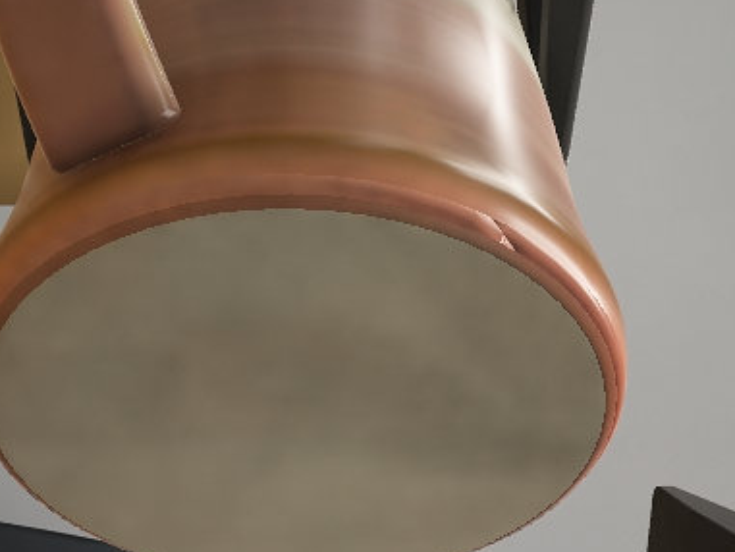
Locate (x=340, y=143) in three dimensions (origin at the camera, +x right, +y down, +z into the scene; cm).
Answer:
(-0.3, -1.5, 14.3)

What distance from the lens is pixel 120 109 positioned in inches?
5.78

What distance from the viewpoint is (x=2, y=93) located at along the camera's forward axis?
554 millimetres

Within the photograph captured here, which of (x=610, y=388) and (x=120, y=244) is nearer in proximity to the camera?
(x=120, y=244)

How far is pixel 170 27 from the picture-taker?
6.60 inches

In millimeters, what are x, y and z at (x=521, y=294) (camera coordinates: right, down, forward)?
(18, 2, 152)

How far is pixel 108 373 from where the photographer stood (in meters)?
0.161

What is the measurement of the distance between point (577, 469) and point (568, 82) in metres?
0.064

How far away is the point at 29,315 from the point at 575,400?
2.76 inches

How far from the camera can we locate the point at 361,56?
0.524 ft

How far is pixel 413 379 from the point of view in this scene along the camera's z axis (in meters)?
0.163

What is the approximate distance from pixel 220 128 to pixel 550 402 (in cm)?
5.7

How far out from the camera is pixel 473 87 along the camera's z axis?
16.6 cm

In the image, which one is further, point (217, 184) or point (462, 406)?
point (462, 406)

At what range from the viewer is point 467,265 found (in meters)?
0.148

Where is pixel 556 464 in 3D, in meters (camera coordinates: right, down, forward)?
(0.026, 0.026, 0.178)

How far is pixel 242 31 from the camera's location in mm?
163

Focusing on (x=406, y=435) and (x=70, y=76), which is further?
(x=406, y=435)

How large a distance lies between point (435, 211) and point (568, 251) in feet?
0.065
